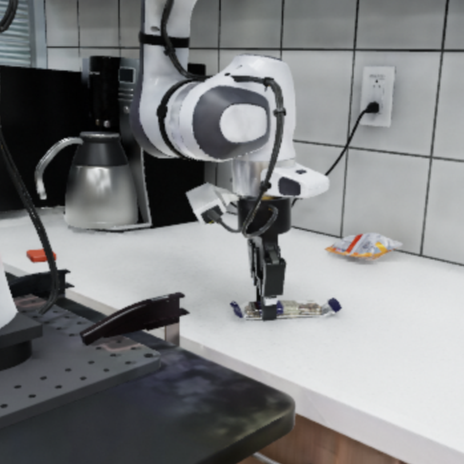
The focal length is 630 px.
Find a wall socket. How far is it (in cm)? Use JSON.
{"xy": [378, 84], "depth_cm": 128.7}
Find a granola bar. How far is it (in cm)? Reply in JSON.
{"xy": [291, 310], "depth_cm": 90.4}
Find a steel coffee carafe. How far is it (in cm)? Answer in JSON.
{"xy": [99, 180], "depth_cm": 131.6}
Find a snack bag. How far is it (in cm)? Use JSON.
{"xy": [374, 243], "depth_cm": 122.7}
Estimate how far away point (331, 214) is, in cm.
142.3
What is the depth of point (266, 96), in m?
0.788
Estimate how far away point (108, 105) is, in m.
1.345
